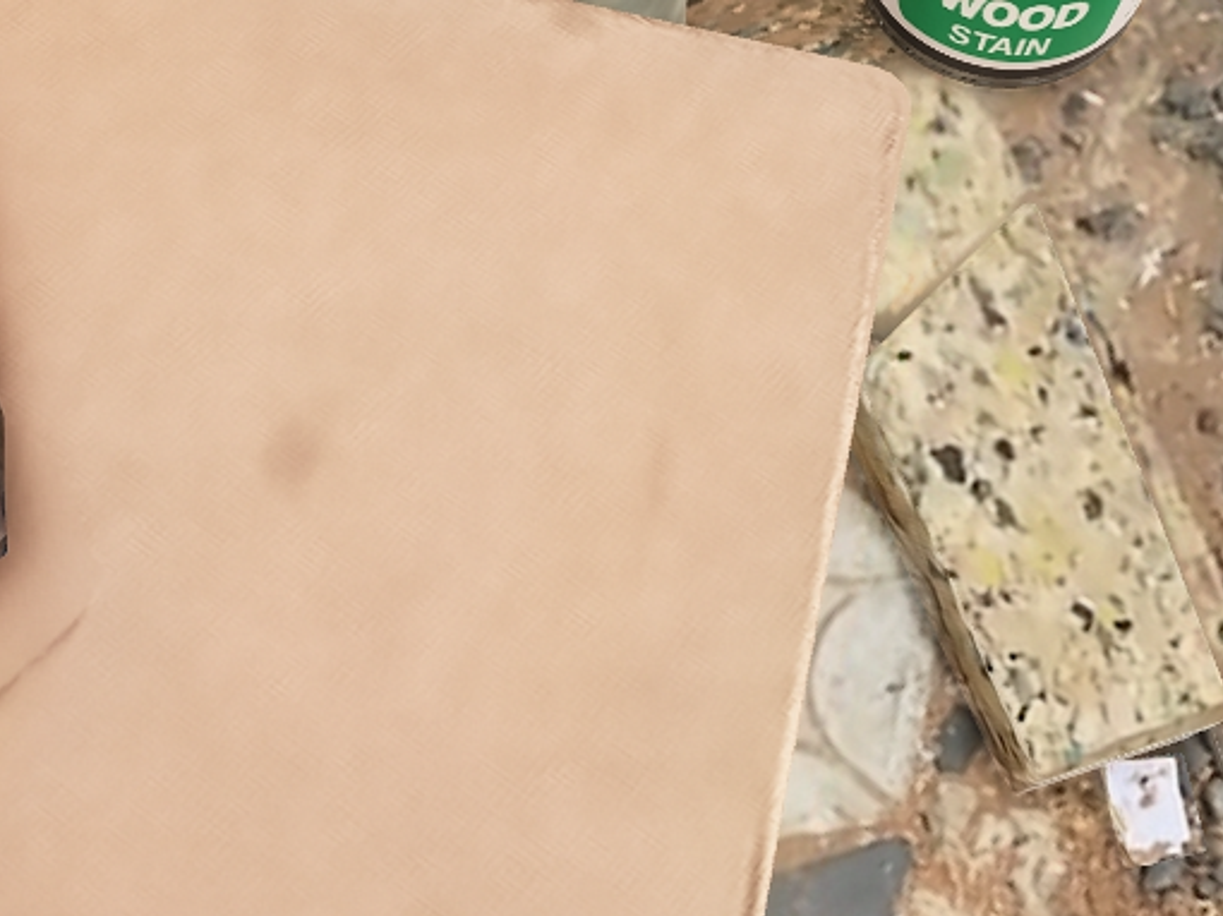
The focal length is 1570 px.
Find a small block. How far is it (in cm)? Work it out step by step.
Pixel: (1149, 830)
Endpoints: (1140, 757), (1165, 860)
Apparent size = √((1165 - 1140)² + (860 - 757)²) = 106 px
True size ≈ 5.3 cm
Distance from the camera = focal length · true size / apparent size = 1570 · 5.3 / 106 = 78.5 cm
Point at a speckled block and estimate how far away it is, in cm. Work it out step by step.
Pixel: (1046, 675)
Endpoints: (932, 295), (1114, 761)
Apparent size = √((1114 - 932)² + (761 - 295)²) = 500 px
True size ≈ 25.2 cm
Distance from the camera = focal length · true size / apparent size = 1570 · 25.2 / 500 = 79.1 cm
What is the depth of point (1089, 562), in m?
0.775
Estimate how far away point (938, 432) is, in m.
0.793
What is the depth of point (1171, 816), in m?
0.804
